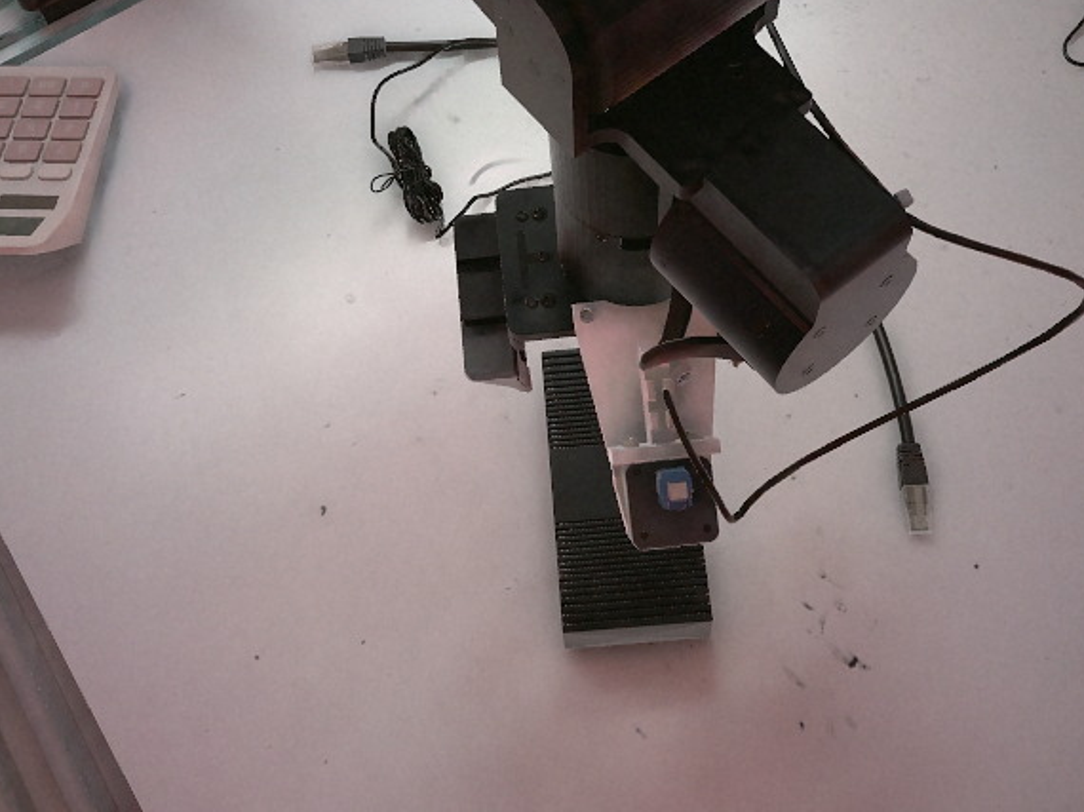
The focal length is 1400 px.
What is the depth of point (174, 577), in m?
0.667
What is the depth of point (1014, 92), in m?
0.763
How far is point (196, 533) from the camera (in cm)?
67.6
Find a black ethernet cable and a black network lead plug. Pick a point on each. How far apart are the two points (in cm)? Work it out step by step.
Black ethernet cable: at (877, 333), depth: about 69.4 cm
Black network lead plug: at (915, 504), depth: about 65.1 cm
Gap in the image plane: about 8.1 cm
Depth gap = 69.4 - 65.1 = 4.3 cm
Straight-line distance = sqrt(gap in the image plane^2 + depth gap^2) = sqrt(8.1^2 + 4.3^2) = 9.2 cm
